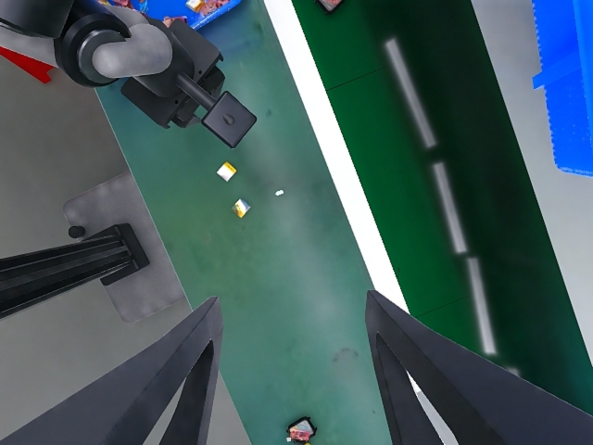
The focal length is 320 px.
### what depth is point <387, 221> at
~53.8 cm

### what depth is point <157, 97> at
~34.1 cm

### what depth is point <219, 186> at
~52.3 cm

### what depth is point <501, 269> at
~55.1 cm

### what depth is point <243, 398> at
~55.1 cm

